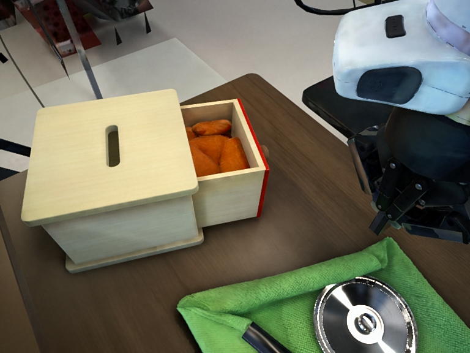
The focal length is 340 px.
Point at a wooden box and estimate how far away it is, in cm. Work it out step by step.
Pixel: (108, 207)
Edges: (23, 195), (269, 159)
Span in the image = √((269 - 23)² + (195 - 159)²) = 249 px
Real span ≈ 22.8 cm
Distance = focal length · real span / span in the image = 340 · 22.8 / 249 = 31.1 cm
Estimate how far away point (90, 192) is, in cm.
30.1
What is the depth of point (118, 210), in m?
0.312
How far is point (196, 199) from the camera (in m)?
0.348
